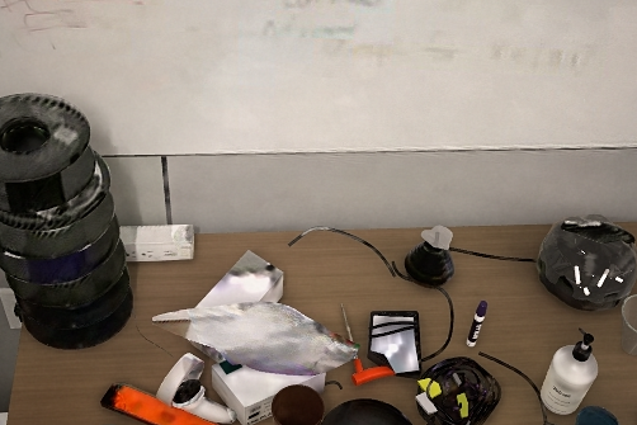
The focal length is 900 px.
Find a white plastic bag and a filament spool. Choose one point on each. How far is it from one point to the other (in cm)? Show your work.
White plastic bag: at (281, 353), depth ~ 153.4 cm
Filament spool: at (114, 319), depth ~ 164.3 cm
Difference across the image ~ 31.5 cm
Depth difference = 164.3 - 153.4 = 10.9 cm
Straight-line distance = sqrt(difference across the image**2 + depth difference**2) = sqrt(31.5**2 + 10.9**2) = 33.3 cm
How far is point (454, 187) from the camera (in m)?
1.829
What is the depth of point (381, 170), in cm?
177.1
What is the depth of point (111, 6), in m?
1.429
